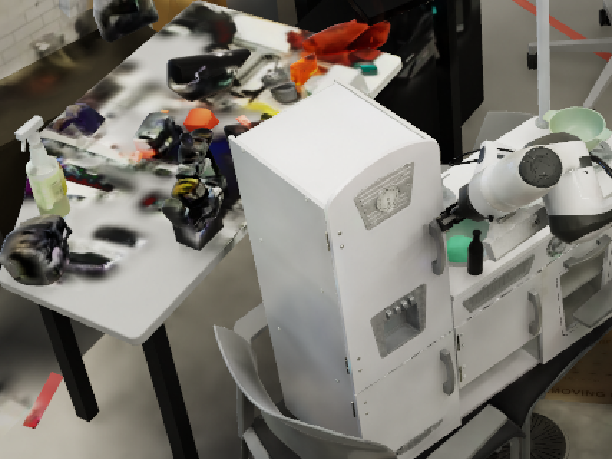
> camera to the point at (529,339) distance pls
2.84 m
> Judging from the image, how far is the white cabinet at (396,311) from the black bottle at (472,250)?
0.21 m
> Pick the nearer of the point at (502,168) and the white cabinet at (396,311).
the point at (502,168)
> Camera distance of the black bottle at (472,250)?
2.57 m
> How far off is the point at (336,248) from whoever took this picture?
2.30 m
> 4 m: is the point at (399,429) farther than that from the camera? True or false?
false
> Can you tell if the point at (284,98) is more than 1.7 m away from the camera? True or false?
true
